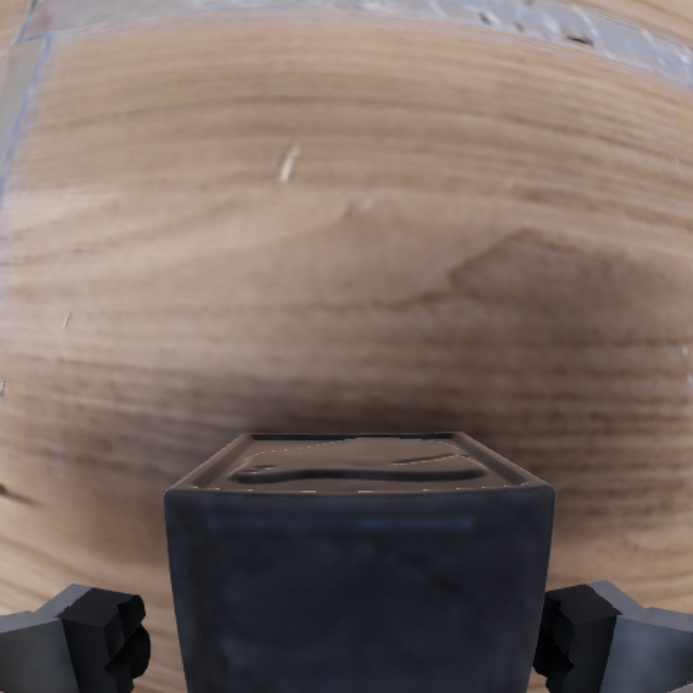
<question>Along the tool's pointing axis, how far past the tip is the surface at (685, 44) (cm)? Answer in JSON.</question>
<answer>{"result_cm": 2.8}</answer>
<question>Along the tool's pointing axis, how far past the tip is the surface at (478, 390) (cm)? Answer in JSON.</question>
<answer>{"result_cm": 3.2}</answer>
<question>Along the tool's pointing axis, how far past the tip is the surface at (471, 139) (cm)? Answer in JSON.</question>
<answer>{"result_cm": 3.0}</answer>
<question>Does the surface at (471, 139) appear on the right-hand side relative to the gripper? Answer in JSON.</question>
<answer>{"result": true}</answer>
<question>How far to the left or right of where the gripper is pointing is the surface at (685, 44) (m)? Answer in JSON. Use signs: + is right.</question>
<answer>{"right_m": 0.128}</answer>
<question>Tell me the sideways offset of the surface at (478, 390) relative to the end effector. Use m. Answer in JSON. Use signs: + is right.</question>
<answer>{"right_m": 0.034}</answer>
